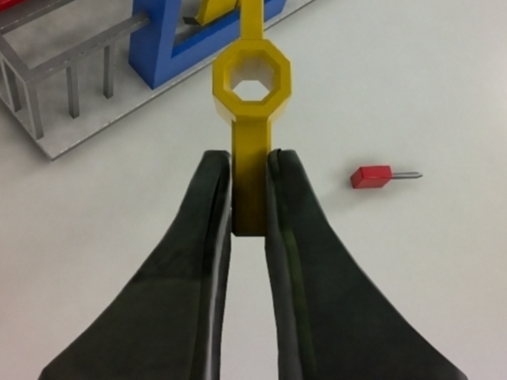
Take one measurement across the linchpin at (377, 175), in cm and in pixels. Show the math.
True span ≈ 4.2 cm
Edges: (350, 177), (422, 174)
Apparent span = √((422 - 350)² + (177 - 174)²) = 72 px
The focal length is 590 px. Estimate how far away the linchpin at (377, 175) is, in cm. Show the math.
Depth = focal length × true span / apparent span = 590 × 4.2 / 72 = 34.4 cm
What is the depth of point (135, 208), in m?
0.299
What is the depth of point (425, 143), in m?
0.357
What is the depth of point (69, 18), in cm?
33.5
